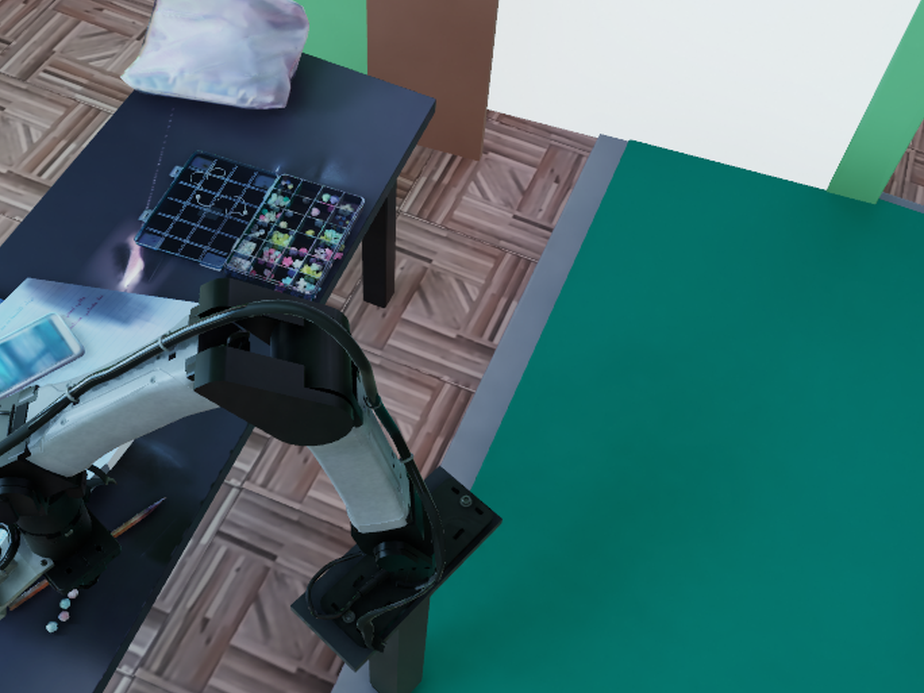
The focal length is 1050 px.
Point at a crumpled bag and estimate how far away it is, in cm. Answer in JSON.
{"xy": [211, 30], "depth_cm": 146.9}
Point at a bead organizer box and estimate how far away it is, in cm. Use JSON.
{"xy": [231, 234], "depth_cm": 137.5}
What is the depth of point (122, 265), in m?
1.333
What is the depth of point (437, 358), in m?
1.815
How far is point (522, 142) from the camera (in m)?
2.144
